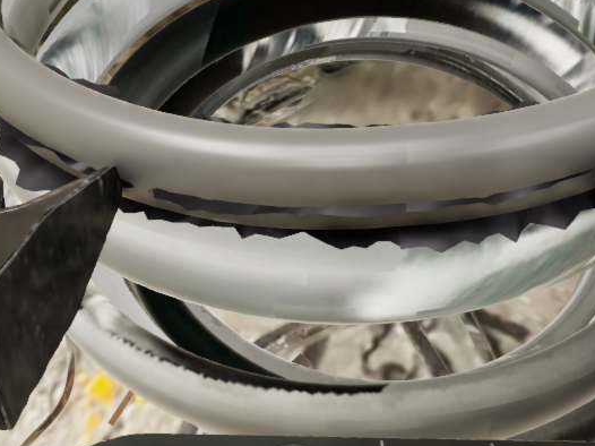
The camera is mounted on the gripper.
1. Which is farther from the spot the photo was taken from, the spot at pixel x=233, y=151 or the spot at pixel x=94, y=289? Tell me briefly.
That's the spot at pixel x=94, y=289.
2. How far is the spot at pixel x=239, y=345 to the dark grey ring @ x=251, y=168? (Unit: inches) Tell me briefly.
6.4 inches or so.
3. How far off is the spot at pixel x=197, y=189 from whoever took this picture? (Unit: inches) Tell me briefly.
Around 4.8 inches.
